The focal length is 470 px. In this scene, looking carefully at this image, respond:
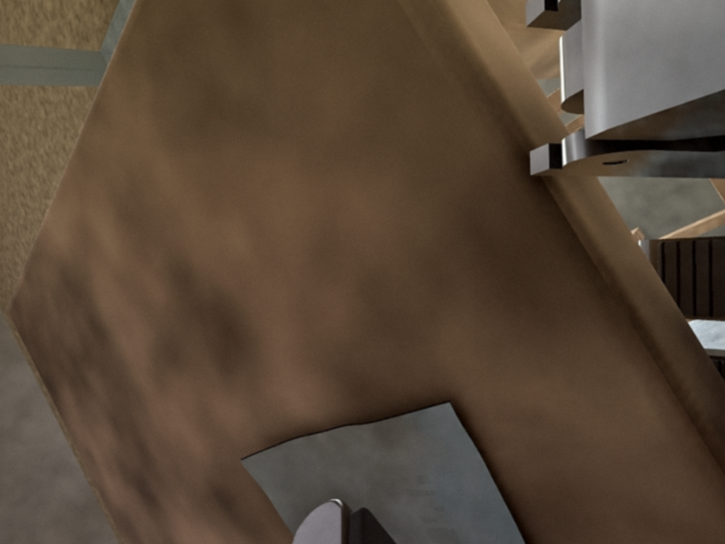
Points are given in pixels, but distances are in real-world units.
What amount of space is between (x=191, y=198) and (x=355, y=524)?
0.090 m

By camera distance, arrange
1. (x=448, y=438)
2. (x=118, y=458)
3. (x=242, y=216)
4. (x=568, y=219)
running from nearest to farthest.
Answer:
(x=568, y=219) → (x=448, y=438) → (x=242, y=216) → (x=118, y=458)

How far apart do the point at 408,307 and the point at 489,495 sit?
1.60 inches

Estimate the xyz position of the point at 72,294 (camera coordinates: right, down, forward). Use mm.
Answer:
(-120, 9, 196)

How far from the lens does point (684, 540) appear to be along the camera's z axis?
7.5 centimetres

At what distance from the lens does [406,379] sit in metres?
0.100

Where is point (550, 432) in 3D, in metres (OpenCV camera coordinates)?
(0.033, 0.028, 0.084)

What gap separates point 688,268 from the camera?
128mm

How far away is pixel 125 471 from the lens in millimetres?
217

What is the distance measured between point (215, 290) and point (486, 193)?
85 mm

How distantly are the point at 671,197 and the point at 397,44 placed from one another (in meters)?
1.474

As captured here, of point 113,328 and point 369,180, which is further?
point 113,328

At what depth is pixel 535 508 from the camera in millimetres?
90

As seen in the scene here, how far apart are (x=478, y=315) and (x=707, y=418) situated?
0.123 ft

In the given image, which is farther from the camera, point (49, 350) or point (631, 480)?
point (49, 350)

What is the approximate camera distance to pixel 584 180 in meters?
0.084

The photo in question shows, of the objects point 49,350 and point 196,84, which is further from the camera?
point 49,350

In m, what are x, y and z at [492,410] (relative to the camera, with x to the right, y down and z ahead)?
(0.025, 0.026, 0.090)

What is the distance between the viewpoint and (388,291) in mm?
96

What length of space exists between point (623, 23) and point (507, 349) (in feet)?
0.177

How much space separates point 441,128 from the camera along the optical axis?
8.0 centimetres

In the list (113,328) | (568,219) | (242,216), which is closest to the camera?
(568,219)

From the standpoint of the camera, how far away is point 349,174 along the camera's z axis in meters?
0.094
